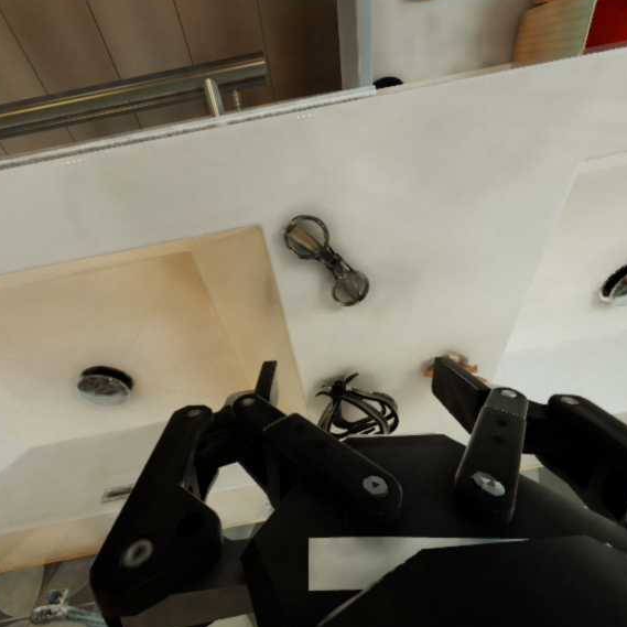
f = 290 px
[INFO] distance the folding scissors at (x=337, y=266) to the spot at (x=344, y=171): 55 millimetres
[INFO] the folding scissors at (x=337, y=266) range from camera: 192 millimetres
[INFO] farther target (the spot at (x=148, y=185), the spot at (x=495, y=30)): The spot at (x=495, y=30)
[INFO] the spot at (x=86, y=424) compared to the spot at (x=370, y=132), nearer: The spot at (x=370, y=132)
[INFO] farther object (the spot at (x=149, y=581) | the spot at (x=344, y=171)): The spot at (x=344, y=171)
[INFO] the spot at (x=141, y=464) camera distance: 406 millimetres
